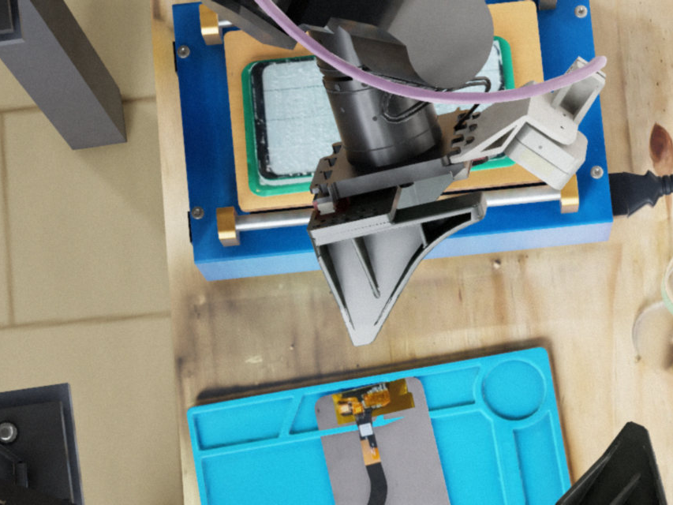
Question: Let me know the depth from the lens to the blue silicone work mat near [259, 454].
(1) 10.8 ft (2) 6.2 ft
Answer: 2

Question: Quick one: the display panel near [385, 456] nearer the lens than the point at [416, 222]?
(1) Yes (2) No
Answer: 2

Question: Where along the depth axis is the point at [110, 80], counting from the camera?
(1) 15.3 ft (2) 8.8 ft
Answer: 2

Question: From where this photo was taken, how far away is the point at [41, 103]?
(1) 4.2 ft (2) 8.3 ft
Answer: 2

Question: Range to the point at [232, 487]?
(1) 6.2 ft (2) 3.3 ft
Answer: 1

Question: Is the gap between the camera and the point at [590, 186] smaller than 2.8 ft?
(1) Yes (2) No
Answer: 2

